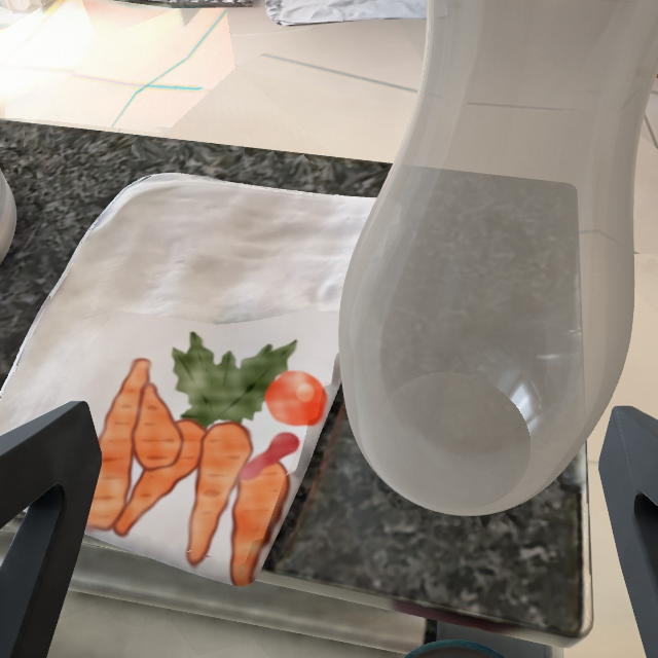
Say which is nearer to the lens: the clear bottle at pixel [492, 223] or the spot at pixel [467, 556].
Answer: the clear bottle at pixel [492, 223]
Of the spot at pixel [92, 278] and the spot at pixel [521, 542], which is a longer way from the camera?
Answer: the spot at pixel [92, 278]
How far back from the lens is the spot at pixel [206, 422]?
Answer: 28.6 cm
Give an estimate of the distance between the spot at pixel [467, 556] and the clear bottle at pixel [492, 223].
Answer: 15.9 cm
